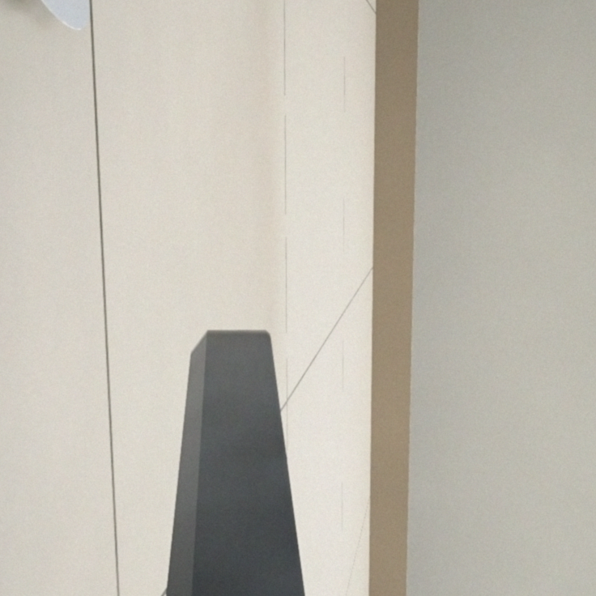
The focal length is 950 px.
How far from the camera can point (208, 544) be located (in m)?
0.142

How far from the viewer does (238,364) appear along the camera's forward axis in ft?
0.704

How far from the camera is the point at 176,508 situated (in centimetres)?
15.9

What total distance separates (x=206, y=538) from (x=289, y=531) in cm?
1.3

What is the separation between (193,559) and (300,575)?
0.052ft

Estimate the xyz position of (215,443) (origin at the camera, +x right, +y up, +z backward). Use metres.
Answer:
(-0.015, -0.027, -0.176)

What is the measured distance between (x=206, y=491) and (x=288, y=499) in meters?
0.014

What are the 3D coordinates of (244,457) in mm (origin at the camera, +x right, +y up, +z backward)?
(-10, -29, -170)

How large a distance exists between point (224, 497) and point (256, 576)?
0.024 meters

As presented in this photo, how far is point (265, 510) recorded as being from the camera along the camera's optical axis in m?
0.152

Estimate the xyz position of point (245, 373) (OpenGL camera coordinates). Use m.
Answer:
(-0.012, -0.017, -0.209)

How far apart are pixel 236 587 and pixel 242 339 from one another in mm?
104

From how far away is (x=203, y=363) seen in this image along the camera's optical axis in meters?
0.216

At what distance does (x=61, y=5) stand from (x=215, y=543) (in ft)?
1.124

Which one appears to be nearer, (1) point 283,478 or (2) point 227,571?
(2) point 227,571

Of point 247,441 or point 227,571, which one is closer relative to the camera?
point 227,571

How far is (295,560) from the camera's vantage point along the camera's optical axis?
0.139 m

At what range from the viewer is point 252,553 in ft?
0.460

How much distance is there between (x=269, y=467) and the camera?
16.7cm

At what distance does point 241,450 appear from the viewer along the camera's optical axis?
173 millimetres
